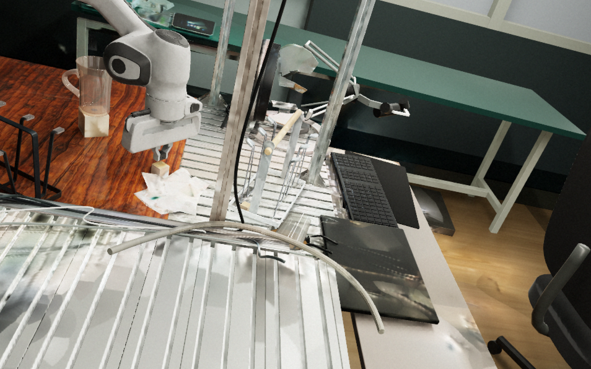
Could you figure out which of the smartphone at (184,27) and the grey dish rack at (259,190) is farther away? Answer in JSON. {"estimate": "smartphone"}
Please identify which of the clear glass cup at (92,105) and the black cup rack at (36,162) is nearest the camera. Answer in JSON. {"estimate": "black cup rack"}
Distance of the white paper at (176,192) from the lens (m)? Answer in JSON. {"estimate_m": 1.18}
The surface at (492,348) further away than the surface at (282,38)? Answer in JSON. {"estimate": false}
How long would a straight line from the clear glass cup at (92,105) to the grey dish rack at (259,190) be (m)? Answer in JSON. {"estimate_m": 0.49}
